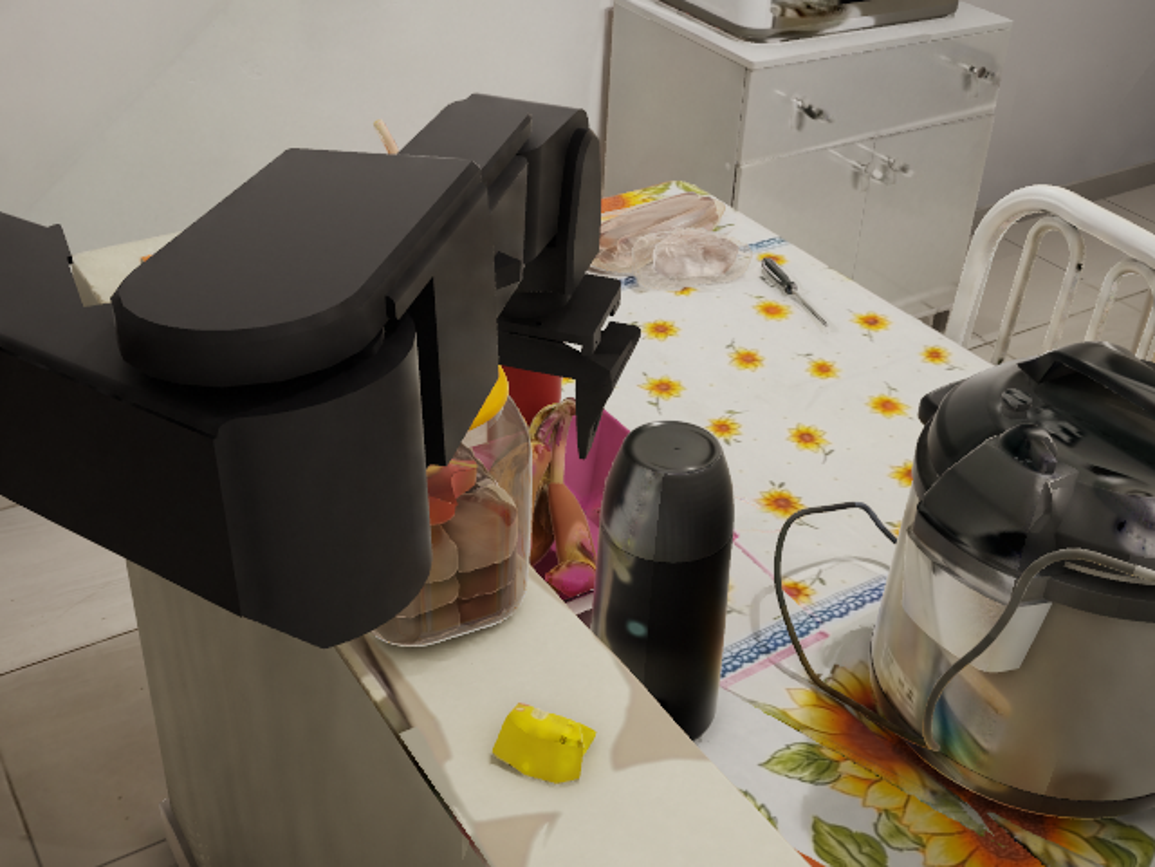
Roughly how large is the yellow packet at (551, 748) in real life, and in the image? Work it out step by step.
True span ~ 5.5 cm
Edge pixels: (502, 729), (582, 760)
Apparent span = sqrt((582 - 502)**2 + (760 - 729)**2) = 86 px
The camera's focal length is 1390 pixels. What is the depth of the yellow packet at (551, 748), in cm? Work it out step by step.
Depth = focal length * true span / apparent span = 1390 * 5.5 / 86 = 88.9 cm
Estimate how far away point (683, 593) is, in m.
1.030
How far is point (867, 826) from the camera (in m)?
1.061
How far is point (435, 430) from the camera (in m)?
0.496
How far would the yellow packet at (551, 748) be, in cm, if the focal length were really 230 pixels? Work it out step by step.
Depth = focal length * true span / apparent span = 230 * 5.5 / 86 = 14.7 cm
